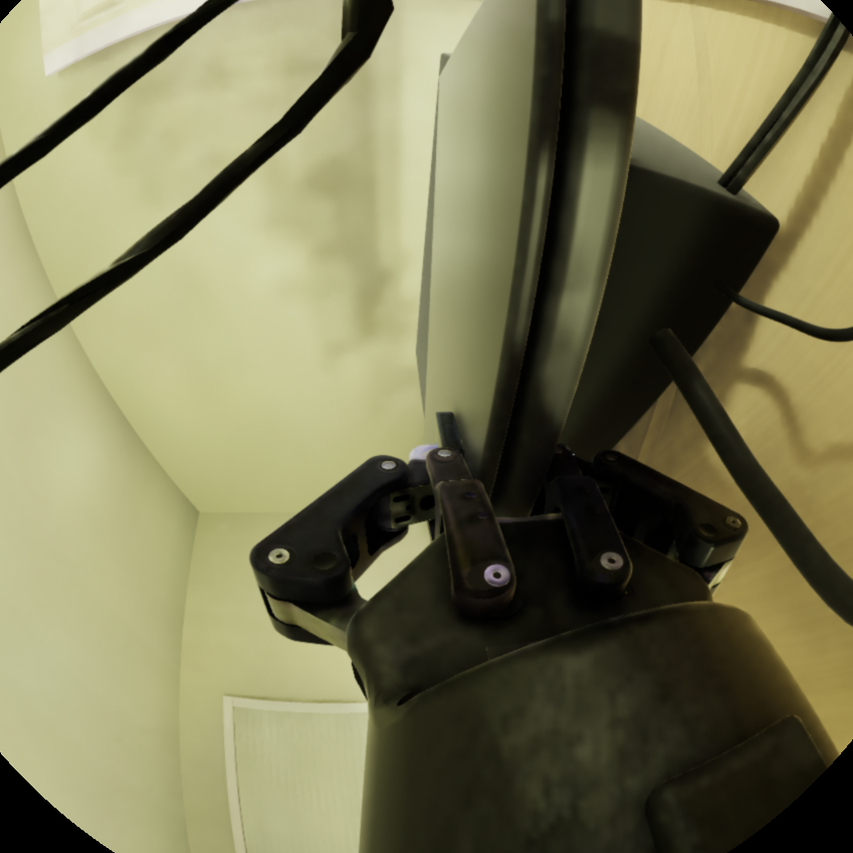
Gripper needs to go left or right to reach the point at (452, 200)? Going by the photo, left.
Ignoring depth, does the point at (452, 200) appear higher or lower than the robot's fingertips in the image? In the image, the point at (452, 200) appears higher than the robot's fingertips.
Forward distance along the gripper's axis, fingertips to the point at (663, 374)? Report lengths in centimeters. About 0.7 cm.
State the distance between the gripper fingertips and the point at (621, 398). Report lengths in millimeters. That's about 82 mm.
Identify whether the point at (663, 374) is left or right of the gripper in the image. For the point at (663, 374), it's right.
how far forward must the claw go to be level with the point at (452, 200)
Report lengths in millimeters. Around 29 mm to go.
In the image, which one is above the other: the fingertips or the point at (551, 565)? The fingertips appear above the point at (551, 565) in the image.
